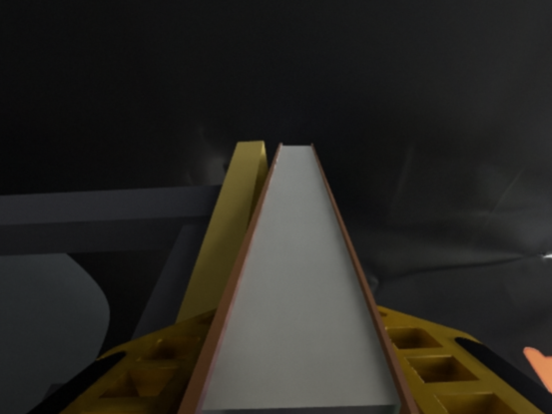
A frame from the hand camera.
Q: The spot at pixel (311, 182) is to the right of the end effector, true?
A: yep
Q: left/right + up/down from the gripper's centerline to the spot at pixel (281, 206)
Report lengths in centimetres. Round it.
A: left: 0 and up: 3
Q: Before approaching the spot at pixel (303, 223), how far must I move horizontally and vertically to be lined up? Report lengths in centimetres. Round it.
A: right: 0 and up: 3
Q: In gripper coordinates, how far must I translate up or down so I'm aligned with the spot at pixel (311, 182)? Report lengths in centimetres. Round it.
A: up: 3
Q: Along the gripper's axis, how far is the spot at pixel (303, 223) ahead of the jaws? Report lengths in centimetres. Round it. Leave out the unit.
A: 2
